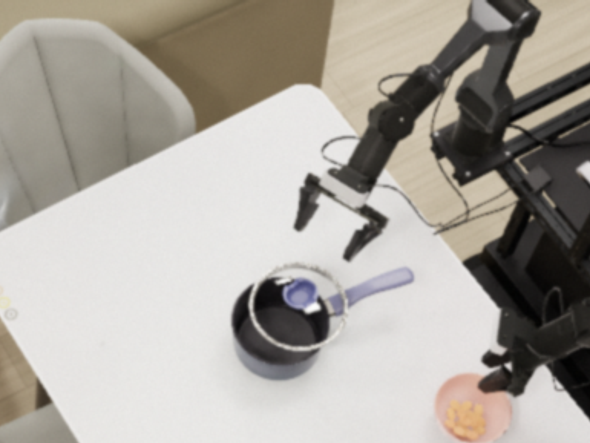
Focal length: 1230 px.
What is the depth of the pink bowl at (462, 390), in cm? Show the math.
Actual size ≈ 12.9 cm
Opposite edges: (434, 410), (511, 410)
Size in pixels = 511 − 434 = 77 px
Depth = focal length × actual size / size in pixels = 1230 × 12.9 / 77 = 206.1 cm
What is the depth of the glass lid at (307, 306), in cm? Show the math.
Actual size ≈ 16.5 cm
Opposite edges: (250, 306), (347, 306)
Size in pixels = 347 − 250 = 97 px
Depth = focal length × actual size / size in pixels = 1230 × 16.5 / 97 = 209.2 cm
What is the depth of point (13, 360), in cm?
292.2
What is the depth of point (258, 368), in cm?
207.6
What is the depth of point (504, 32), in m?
1.926
